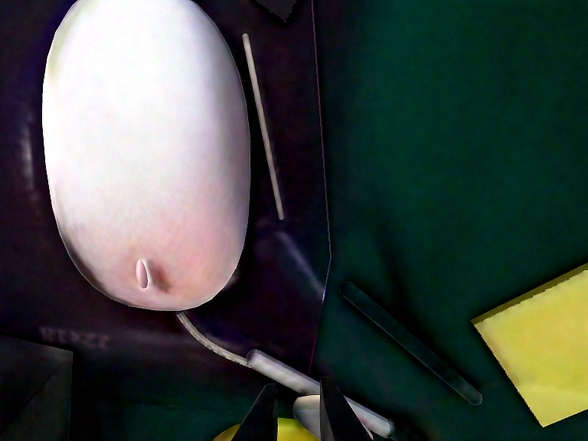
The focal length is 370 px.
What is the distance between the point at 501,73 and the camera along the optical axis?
0.133m

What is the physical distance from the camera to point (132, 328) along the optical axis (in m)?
0.167

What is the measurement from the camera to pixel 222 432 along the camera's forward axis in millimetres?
191

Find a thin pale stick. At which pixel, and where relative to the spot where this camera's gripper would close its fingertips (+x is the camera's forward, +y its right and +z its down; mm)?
(259,109), offset (26, -14, -92)

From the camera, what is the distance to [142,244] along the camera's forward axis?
126 mm

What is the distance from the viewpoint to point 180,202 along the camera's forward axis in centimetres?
11.9

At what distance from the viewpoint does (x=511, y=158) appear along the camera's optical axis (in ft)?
0.470

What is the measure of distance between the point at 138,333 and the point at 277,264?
0.241 feet

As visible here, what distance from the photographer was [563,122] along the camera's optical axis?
0.139m

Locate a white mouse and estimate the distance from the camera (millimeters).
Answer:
[147,210], 120 millimeters

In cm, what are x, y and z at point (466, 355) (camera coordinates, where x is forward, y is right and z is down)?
(17.4, 8.2, 6.4)

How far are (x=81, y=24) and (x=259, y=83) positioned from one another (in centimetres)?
5.6

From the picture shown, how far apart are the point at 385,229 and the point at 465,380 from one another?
91mm

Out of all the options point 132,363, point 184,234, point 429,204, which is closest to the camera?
point 184,234

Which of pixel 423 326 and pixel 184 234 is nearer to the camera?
pixel 184 234

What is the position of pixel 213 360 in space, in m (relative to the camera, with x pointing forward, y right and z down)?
(0.172, -0.038, 0.066)

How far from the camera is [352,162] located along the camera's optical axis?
0.473ft

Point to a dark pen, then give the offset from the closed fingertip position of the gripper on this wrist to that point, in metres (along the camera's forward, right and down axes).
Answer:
[472, 399], offset (0.067, 0.084, 0.033)

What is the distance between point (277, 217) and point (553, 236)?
0.381 feet
